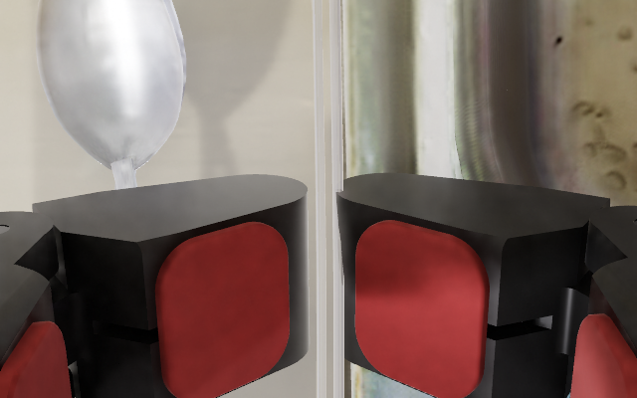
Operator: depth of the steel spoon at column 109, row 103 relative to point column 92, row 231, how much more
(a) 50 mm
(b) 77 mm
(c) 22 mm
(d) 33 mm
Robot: b
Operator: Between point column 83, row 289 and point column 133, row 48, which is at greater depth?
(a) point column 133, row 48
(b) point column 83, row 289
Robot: a
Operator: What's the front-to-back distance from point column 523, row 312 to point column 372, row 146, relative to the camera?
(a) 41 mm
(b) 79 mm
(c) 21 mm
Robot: b
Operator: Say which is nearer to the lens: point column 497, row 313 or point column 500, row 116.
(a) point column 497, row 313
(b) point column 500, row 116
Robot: a
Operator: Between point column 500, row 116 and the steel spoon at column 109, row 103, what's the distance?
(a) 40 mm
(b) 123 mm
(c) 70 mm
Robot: b
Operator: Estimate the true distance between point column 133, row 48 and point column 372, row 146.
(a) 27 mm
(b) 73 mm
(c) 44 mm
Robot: b
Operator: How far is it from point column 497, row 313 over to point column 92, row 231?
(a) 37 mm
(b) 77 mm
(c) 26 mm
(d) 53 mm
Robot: b
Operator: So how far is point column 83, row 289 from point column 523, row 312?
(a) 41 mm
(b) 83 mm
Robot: b
